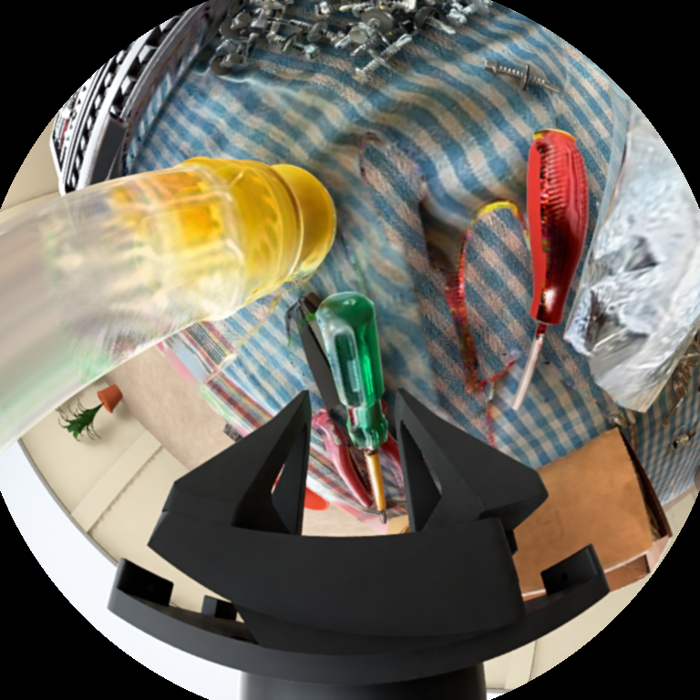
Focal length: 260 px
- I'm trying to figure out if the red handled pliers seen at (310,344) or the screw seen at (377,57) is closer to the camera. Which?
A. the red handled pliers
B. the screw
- B
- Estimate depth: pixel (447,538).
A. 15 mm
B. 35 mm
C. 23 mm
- B
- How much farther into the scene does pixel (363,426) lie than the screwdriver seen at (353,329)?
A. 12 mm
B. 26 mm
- B
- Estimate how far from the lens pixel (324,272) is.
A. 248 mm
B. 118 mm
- B
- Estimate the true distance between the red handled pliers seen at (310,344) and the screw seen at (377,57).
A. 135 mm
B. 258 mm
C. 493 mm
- A
